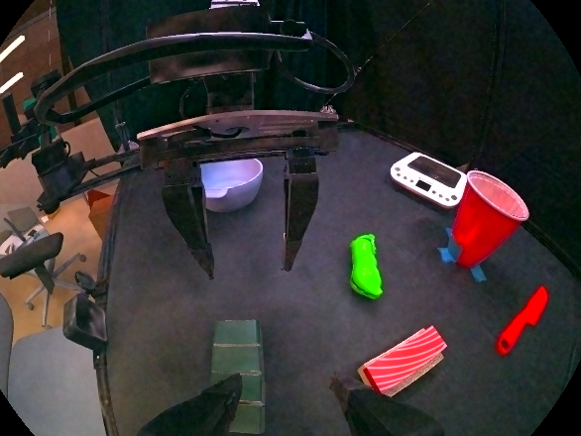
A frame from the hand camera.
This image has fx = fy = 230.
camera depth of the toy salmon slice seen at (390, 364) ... 14.0 cm
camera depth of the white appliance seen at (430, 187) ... 36.3 cm
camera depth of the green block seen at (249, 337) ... 15.6 cm
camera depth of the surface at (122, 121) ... 49.6 cm
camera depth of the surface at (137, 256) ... 26.1 cm
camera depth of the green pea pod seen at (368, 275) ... 20.8 cm
